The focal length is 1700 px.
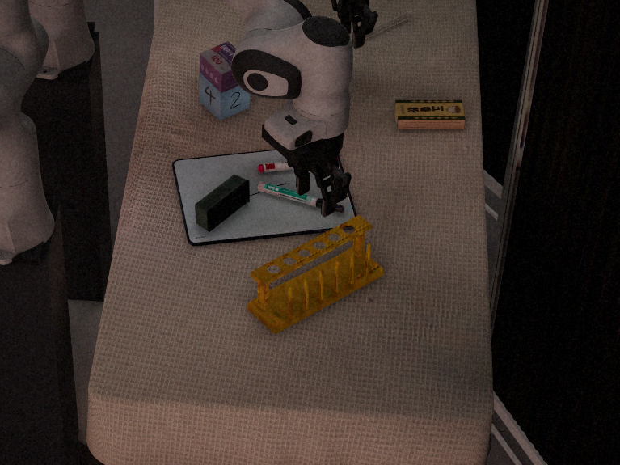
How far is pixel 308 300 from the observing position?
2789 mm

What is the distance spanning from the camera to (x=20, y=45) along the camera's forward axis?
8.748ft

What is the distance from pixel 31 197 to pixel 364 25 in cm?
72.3

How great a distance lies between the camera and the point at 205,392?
8.791ft

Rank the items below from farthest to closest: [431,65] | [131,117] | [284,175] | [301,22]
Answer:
[131,117], [431,65], [284,175], [301,22]

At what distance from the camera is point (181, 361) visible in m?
2.726

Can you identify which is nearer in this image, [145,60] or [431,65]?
[431,65]

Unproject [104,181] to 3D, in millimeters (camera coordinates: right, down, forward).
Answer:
(-430, -107, 3569)

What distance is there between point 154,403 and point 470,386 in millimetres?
500

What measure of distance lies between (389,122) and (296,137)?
0.654 metres

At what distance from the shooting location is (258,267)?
2.886 metres

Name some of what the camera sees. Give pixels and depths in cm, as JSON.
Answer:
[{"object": "yellow test tube rack", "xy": [319, 294], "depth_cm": 280.8}, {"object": "clear thin tube", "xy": [407, 16], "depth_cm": 340.0}, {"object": "eraser", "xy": [208, 209], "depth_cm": 290.7}, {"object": "light blue cube", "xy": [230, 98], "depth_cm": 314.2}]

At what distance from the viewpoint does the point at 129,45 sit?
448.7 centimetres

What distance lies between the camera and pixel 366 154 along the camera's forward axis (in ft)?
10.199

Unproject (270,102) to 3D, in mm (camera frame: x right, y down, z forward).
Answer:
(-75, -245, 3206)

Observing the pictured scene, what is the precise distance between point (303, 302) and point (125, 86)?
5.552 feet

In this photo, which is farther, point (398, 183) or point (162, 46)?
point (162, 46)

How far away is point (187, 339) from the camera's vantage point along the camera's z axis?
2.760 metres
